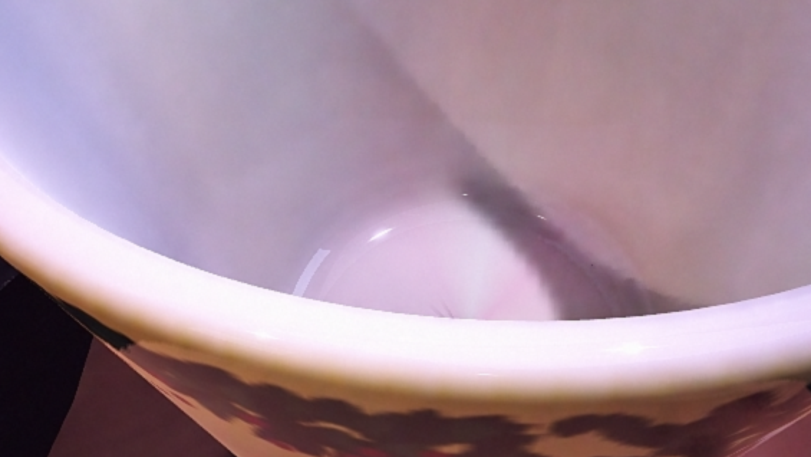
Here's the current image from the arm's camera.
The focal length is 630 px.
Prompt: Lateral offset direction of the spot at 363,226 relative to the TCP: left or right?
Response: Left.

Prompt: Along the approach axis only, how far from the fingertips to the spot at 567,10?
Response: Estimated 0.031 meters.

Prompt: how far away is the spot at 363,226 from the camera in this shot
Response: Around 0.117 meters.

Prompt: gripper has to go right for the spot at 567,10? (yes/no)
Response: Yes

